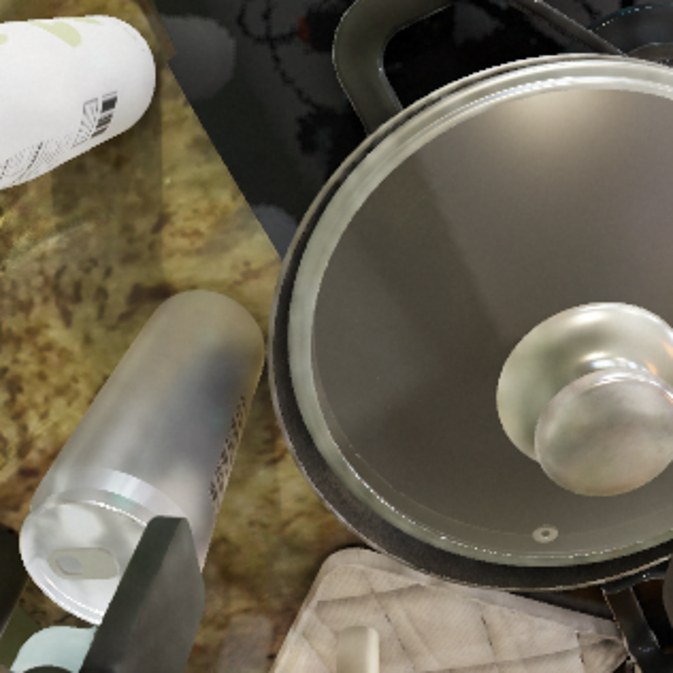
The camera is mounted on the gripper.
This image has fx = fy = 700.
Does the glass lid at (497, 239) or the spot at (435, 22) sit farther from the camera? The spot at (435, 22)
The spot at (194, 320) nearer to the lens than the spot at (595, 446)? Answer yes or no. No
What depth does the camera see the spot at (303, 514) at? 374 millimeters
